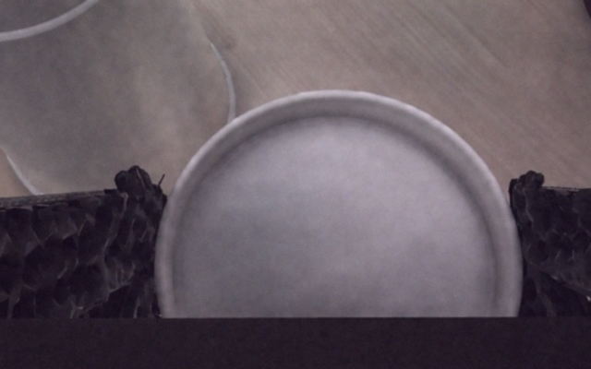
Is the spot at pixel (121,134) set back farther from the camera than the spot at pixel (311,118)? Yes.
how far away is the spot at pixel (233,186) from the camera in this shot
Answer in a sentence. Judging by eye, the spot at pixel (233,186) is 11.0 cm from the camera.
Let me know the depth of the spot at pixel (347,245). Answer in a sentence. Looking through the camera, the spot at pixel (347,245) is about 10.6 cm away.
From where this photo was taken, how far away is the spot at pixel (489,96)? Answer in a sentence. The z-distance from the camera to the spot at pixel (489,96) is 23.9 cm.
